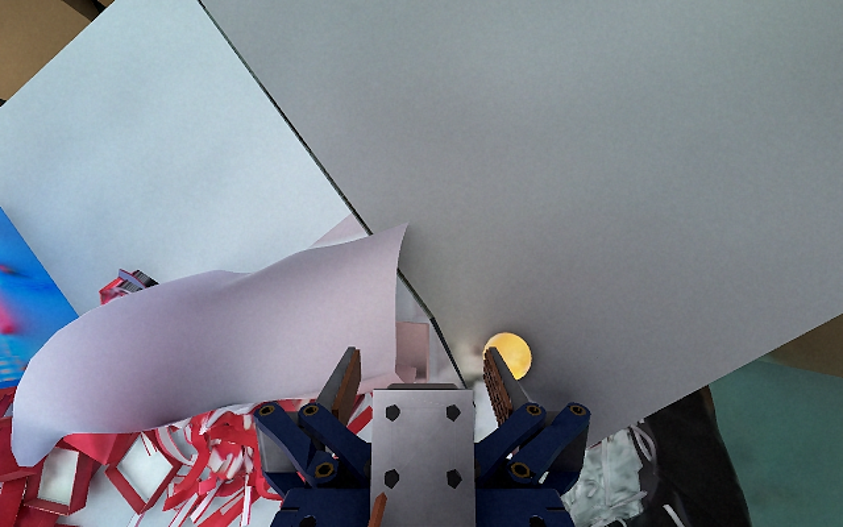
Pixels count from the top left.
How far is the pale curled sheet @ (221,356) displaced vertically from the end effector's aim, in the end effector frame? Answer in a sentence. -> In the gripper frame, the vertical correction needed to align with the pale curled sheet @ (221,356) is 3.4 inches down.
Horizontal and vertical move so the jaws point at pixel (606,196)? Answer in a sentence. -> In the wrist camera view, aligning the jaws with pixel (606,196) takes a move of 9.7 inches to the right and 3.4 inches up.
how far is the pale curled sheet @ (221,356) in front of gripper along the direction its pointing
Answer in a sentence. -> Along the gripper's pointing direction, the pale curled sheet @ (221,356) lies ahead of the fingertips by 5.5 inches.
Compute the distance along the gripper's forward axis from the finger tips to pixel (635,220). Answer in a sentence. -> In the gripper's forward direction, the gap from the tips to pixel (635,220) measures 9.1 inches.
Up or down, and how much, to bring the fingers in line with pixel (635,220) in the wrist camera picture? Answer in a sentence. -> In the gripper frame, the vertical correction needed to align with pixel (635,220) is 2.3 inches up.
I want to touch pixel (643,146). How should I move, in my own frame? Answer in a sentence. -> Using the gripper's own axes, the move from the fingertips to pixel (643,146) is 11.6 inches to the right, 6.0 inches up and 10.4 inches forward.
